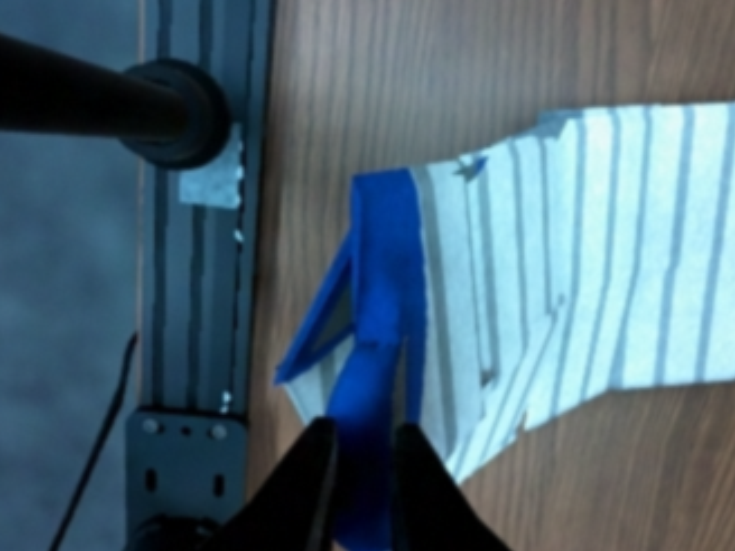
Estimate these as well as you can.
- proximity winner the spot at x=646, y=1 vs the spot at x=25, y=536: The spot at x=646, y=1
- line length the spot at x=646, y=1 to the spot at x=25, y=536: 62.7 in
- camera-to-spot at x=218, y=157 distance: 10.1 in
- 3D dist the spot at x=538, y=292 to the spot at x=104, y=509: 53.1 in
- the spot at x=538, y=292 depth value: 8.2 in
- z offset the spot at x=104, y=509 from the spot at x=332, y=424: 44.2 in
